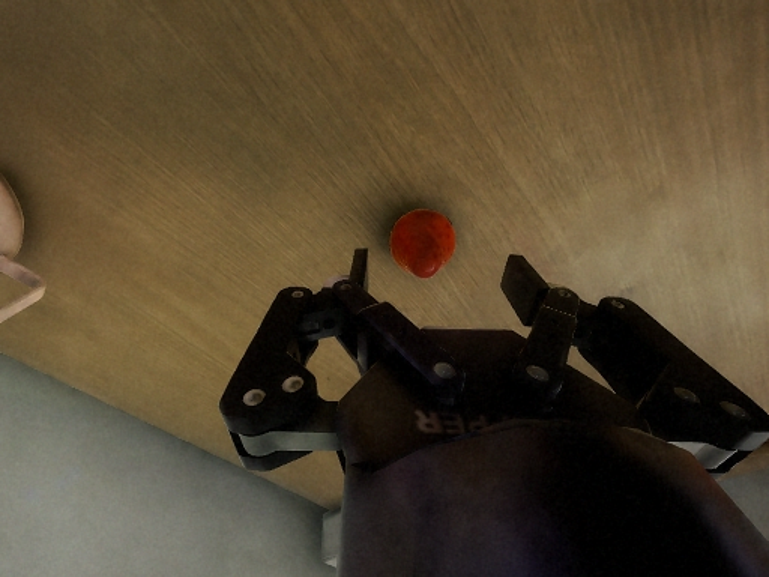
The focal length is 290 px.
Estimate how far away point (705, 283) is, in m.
0.234
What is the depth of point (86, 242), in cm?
21.4
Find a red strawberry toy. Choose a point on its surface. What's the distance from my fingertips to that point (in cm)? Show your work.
Where the fingertips would meet: pixel (435, 258), depth ~ 17.4 cm
Red strawberry toy: pixel (409, 244), depth ~ 17.6 cm
Ahead = object depth - fingertip depth = 17.6 - 17.4 = 0.2 cm
Right of the fingertips ~ -1.5 cm
Down from the fingertips ~ -0.9 cm
Distance = sqrt(ahead**2 + right**2 + down**2) = sqrt(0.2**2 + (-1.5)**2 + (-0.9)**2) = 1.8 cm
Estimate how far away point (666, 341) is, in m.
0.098
